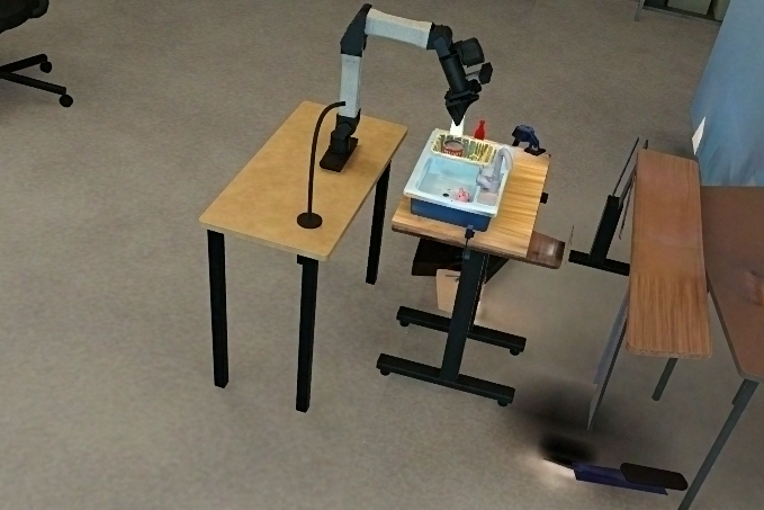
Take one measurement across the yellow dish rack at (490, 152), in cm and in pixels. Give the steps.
Real size ≈ 18.3 cm
Edges: (434, 142), (492, 156)
Size in the image = √((492 - 434)² + (156 - 142)²) = 60 px
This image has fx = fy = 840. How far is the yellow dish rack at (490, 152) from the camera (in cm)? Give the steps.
Depth = focal length · real size / size in the image = 840 · 18.3 / 60 = 256.2 cm
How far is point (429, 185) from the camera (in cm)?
250.8
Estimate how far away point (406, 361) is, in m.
2.892
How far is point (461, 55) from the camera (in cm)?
237.5
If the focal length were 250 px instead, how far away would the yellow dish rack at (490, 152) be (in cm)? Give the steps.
Depth = focal length · real size / size in the image = 250 · 18.3 / 60 = 76.2 cm
